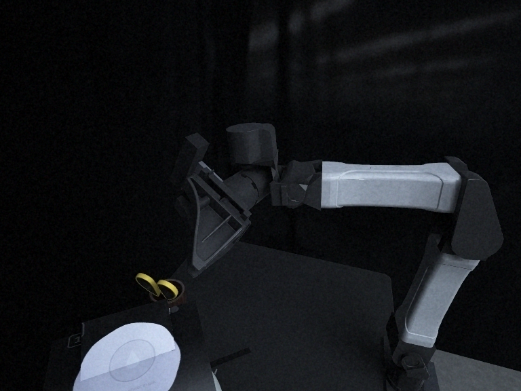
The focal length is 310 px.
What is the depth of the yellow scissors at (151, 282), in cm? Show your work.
Physical size ≈ 9.0 cm
Endpoints: (136, 275), (176, 295)
Apparent size = √((176 − 136)² + (295 − 275)²) = 45 px
Distance = focal length × physical size / apparent size = 310 × 9.0 / 45 = 62.0 cm
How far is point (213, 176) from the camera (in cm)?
41.3
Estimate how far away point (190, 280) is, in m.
0.86
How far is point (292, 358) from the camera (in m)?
0.66
